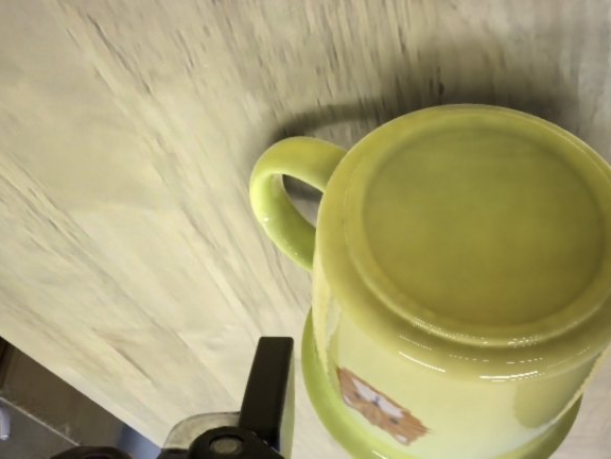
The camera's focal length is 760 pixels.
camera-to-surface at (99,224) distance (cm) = 31.5
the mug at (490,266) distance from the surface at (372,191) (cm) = 3.6
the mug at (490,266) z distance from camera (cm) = 18.6
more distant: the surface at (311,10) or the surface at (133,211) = surface at (133,211)
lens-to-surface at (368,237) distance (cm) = 19.1
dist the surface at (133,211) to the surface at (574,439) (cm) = 36.2
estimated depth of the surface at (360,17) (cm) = 19.5
